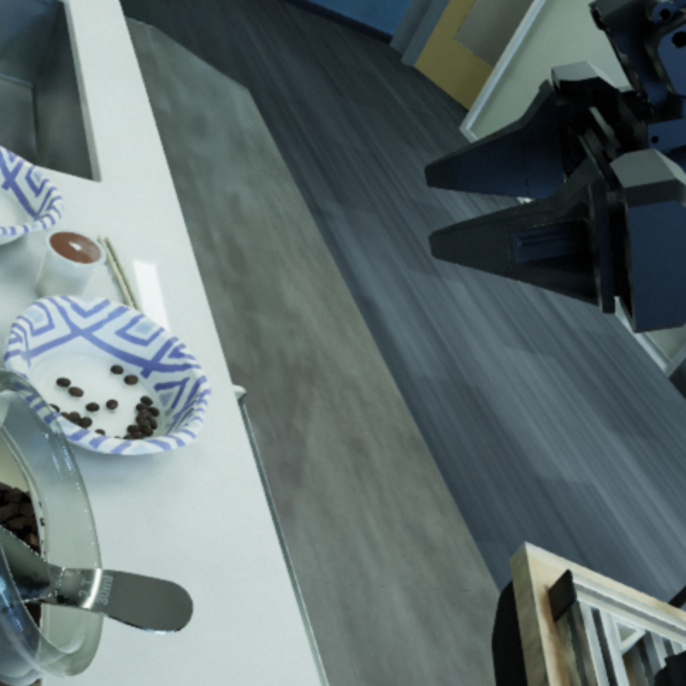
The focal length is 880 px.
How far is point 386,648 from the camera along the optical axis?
1.776 m

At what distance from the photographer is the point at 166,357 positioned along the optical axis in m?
0.672

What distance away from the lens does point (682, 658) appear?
612 mm

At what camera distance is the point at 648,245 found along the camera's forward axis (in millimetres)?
322

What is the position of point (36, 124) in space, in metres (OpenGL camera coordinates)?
(-0.454, 0.324, -1.279)

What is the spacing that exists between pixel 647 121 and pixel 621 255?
0.065 meters

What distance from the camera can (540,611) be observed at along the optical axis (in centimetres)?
85.5

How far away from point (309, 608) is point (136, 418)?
1.223 m

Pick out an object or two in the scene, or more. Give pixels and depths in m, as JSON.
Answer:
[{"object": "black spoon", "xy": [48, 584], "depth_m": 0.378}]

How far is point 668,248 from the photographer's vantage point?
32.2cm

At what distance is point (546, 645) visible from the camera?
0.821 metres

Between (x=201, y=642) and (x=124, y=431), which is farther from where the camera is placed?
(x=124, y=431)

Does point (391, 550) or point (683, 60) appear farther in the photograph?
point (391, 550)

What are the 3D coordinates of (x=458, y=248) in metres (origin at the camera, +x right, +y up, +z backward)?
(0.049, 0.040, -0.377)

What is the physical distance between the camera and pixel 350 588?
1855 millimetres

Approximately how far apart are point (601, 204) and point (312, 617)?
1.540 metres

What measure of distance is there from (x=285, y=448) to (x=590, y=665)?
4.508 ft

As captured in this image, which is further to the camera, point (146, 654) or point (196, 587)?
point (196, 587)
